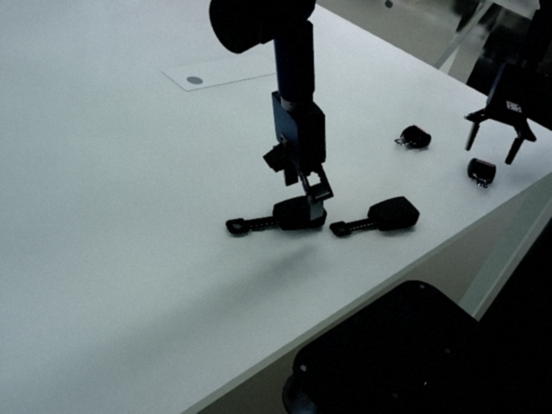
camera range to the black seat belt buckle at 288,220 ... 829 mm.
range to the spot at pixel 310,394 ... 1037 mm.
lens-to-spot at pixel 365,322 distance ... 1212 mm.
